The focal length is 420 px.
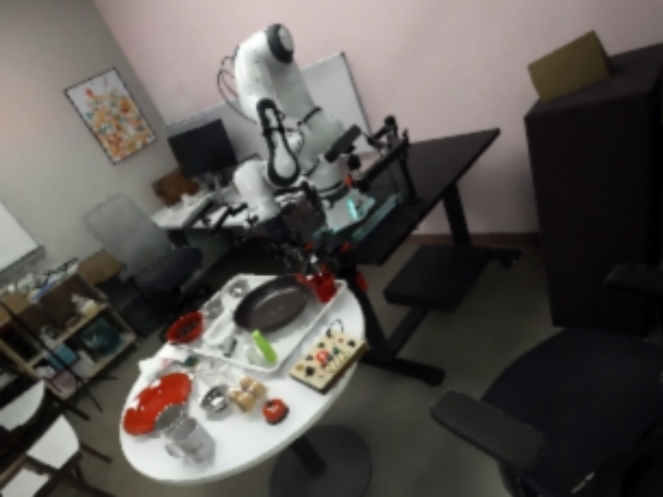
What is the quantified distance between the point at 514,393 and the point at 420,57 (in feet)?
5.690

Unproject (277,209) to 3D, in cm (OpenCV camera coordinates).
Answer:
(-18.2, -10.4, 134.6)

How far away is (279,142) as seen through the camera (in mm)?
1280

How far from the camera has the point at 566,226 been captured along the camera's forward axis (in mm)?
1651

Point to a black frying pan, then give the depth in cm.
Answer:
(292, 298), 155.5 cm

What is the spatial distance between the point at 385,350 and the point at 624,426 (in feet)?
3.431

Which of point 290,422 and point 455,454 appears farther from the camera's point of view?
point 455,454

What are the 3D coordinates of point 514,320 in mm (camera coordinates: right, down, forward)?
(871, 378, 2062)

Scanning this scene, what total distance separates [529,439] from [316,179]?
1.117m

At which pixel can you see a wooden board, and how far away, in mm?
(318, 372), 1123 mm

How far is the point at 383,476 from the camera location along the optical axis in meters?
1.578

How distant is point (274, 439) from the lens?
3.298 ft

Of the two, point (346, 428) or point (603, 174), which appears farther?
point (346, 428)

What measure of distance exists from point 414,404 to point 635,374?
0.924 m

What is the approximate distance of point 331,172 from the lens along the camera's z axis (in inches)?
63.42

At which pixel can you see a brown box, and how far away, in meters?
[577, 59], 1.499 meters

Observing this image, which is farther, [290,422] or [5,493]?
[5,493]

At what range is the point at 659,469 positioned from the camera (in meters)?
0.636

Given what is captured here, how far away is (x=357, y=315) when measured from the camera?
1.328 meters

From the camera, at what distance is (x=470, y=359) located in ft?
6.384
